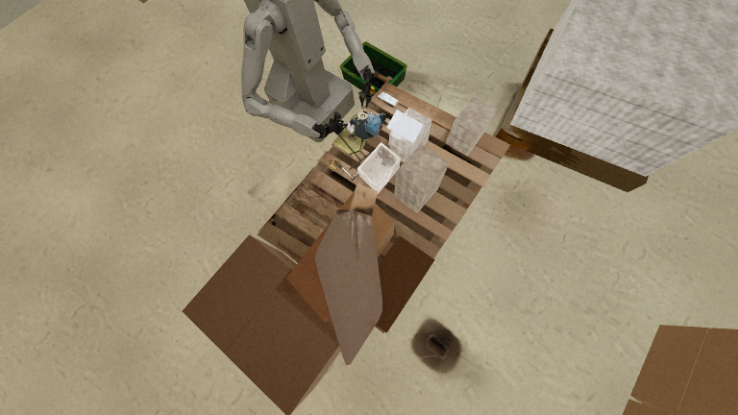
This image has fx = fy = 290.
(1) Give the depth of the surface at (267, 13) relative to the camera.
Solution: Approx. 1.46 m.
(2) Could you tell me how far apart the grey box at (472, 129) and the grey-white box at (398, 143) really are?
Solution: Approx. 0.45 m.
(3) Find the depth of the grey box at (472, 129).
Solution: Approx. 1.72 m.
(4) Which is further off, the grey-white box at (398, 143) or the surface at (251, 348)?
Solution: The grey-white box at (398, 143).
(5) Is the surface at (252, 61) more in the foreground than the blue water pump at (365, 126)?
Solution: Yes.
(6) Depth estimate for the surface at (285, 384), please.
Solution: Approx. 1.33 m.
